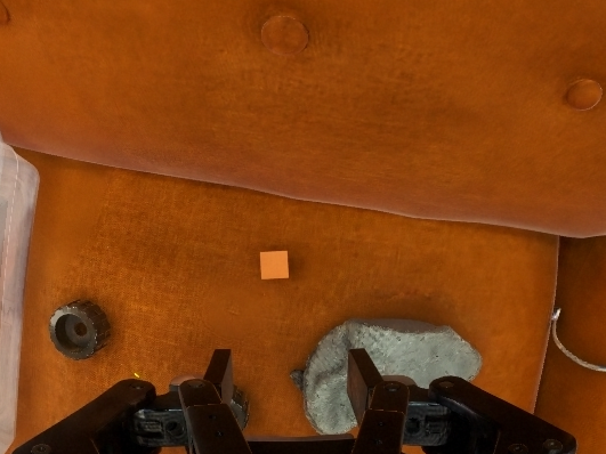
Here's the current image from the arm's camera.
What's the planar correction from the current tool axis to the thin cable? Roughly is fine. Say it as you would aloud.
Right thirty-one centimetres, down ten centimetres

What's the planar correction from the current tool axis to the surface at (x=61, y=100)? Roughly is fine. Say it as you would aloud.
Left sixteen centimetres, up fourteen centimetres

How far ahead of the fingertips, in the direction they point, is the dark ribbed ring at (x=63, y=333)? Roughly is fine. Say it as you would aloud.
Twenty centimetres

Relative to my gripper, is the dark ribbed ring on the left or the right?
Left

